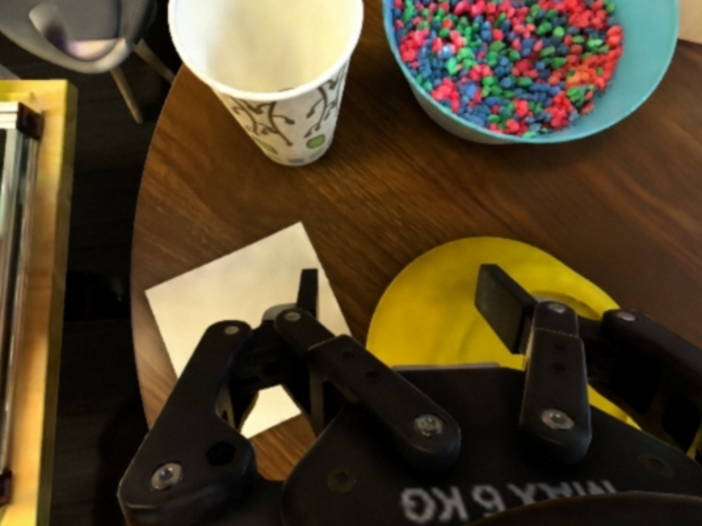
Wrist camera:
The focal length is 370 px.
the blue bowl @ (652, 20) depth value (cm) = 23
est. distance the paper cup @ (274, 4) to the point at (471, 60) (cm) = 13
the point at (228, 63)–the blue bowl @ (652, 20) distance (cm) = 26
depth of the paper cup @ (274, 4) (cm) = 20
